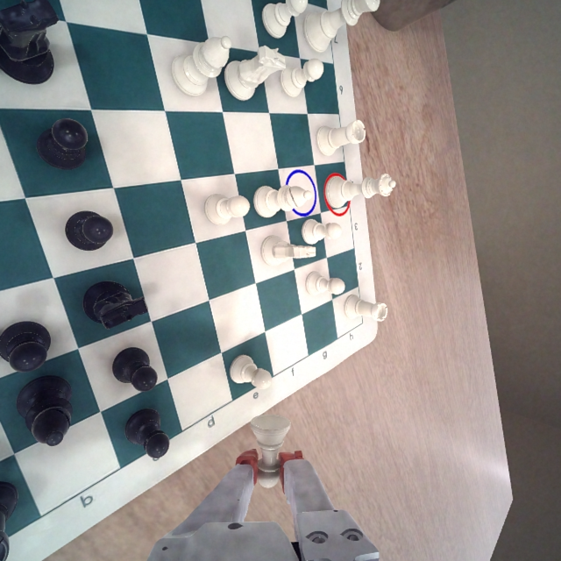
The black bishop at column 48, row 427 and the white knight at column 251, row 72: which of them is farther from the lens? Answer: Looks like the white knight.
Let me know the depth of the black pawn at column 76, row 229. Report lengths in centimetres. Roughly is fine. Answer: Around 16 centimetres.
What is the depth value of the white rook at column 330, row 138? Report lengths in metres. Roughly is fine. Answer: 0.26 metres, roughly.
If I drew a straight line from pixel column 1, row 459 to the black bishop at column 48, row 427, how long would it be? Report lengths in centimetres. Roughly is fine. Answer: It's about 5 centimetres.
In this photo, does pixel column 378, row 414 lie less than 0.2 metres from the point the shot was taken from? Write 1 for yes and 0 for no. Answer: 0
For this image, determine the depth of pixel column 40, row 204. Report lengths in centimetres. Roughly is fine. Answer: Depth: 16 centimetres.
